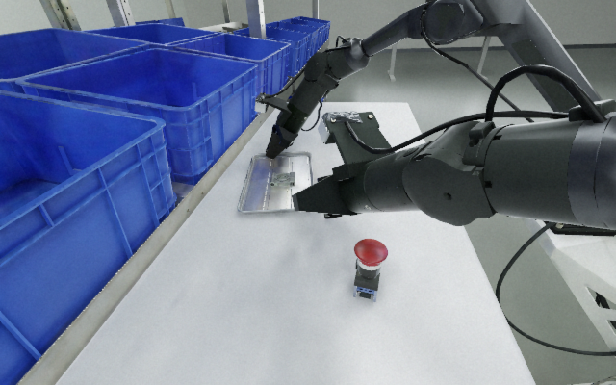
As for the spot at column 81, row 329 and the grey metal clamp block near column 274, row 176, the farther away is the grey metal clamp block near column 274, row 176.
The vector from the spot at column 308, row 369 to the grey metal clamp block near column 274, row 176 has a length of 376 mm.
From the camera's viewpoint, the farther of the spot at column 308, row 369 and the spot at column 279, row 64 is the spot at column 279, row 64.
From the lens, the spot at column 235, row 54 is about 1241 mm away.
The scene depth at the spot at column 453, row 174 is 176 mm.
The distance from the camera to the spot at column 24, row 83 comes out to 481 mm.
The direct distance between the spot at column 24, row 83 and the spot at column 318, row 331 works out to 630 mm.
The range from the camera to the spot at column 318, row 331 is 327 mm.
